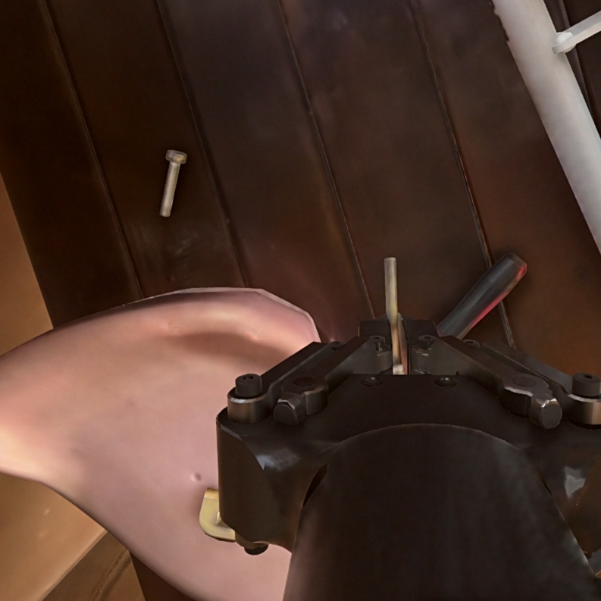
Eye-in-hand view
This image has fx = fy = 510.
> How far does the hand have to reach forward to get level with the ratchet seen at (479, 298)? Round it.
Around 0.06 m.
> how to center the jaws on the silver bolt seen at (181, 158)? left or right, up or down, how much
Round it.
0.13 m to the left, then 0.07 m up.
> how far forward along the tool axis is the silver bolt seen at (181, 158) relative to the finger tips
Round it.
Around 0.10 m.
> Should the end effector go left or right so it's aligned with the ratchet seen at (479, 298)?
Right.
